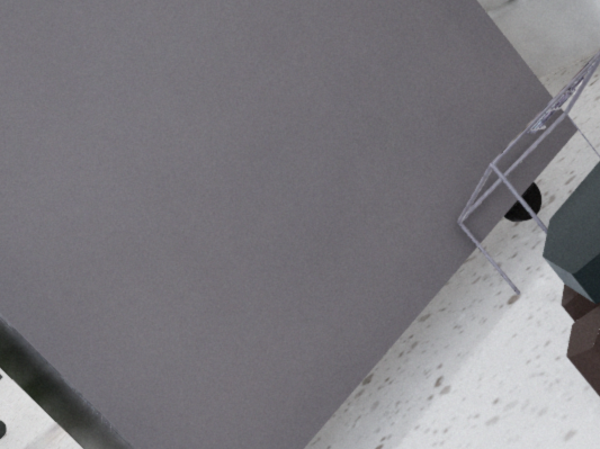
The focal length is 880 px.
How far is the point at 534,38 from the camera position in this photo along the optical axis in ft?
4.247

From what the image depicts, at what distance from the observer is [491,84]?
91.9 centimetres

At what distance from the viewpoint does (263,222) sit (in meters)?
0.808

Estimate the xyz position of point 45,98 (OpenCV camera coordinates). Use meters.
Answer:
(-0.218, -0.108, 0.753)

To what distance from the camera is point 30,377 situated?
998 millimetres

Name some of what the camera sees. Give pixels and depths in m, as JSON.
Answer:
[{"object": "container", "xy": [580, 74], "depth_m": 0.753}]

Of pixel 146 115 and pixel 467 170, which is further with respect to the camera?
pixel 467 170

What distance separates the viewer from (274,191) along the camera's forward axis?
32.11 inches

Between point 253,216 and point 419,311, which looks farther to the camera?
point 419,311

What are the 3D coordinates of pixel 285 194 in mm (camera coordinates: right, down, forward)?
(-14, -28, 819)

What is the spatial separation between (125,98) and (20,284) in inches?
7.27

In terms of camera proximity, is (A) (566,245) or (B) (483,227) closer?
(A) (566,245)

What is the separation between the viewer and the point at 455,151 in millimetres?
895

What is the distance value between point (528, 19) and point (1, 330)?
86.2 cm

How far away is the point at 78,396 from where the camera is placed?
0.773 metres

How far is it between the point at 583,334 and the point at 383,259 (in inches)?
10.27

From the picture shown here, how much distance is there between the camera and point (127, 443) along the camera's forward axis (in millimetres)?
773

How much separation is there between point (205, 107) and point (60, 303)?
21.7cm
